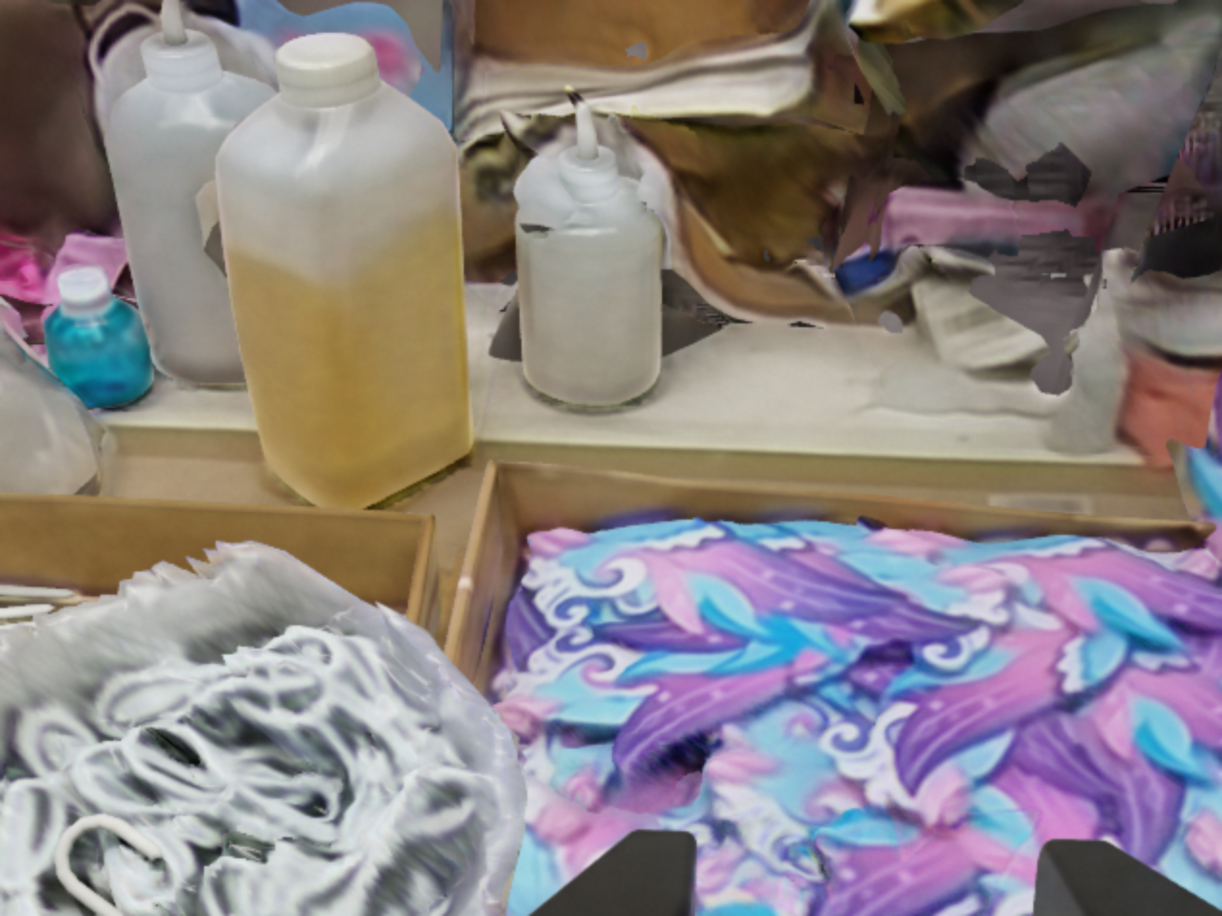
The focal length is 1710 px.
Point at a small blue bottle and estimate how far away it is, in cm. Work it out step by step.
Position in the image: (116, 345)
Edge pixels: (48, 360), (149, 346)
Span in pixels = √((149 − 48)² + (360 − 346)²) = 102 px
Actual span ≈ 4.9 cm
Depth = focal length × actual span / span in pixels = 1710 × 4.9 / 102 = 82.1 cm
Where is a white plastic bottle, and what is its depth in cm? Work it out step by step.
Position in the image: (595, 358)
Edge pixels: (589, 200), (589, 406)
Span in pixels = 406 − 200 = 206 px
Actual span ≈ 10.9 cm
Depth = focal length × actual span / span in pixels = 1710 × 10.9 / 206 = 90.5 cm
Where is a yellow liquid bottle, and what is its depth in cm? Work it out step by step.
Position in the image: (378, 224)
Edge pixels: (231, 304), (463, 287)
Span in pixels = √((463 − 231)² + (304 − 287)²) = 233 px
Actual span ≈ 10.2 cm
Depth = focal length × actual span / span in pixels = 1710 × 10.2 / 233 = 74.9 cm
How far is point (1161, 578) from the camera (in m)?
0.737
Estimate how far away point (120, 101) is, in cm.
82.4
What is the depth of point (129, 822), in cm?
43.6
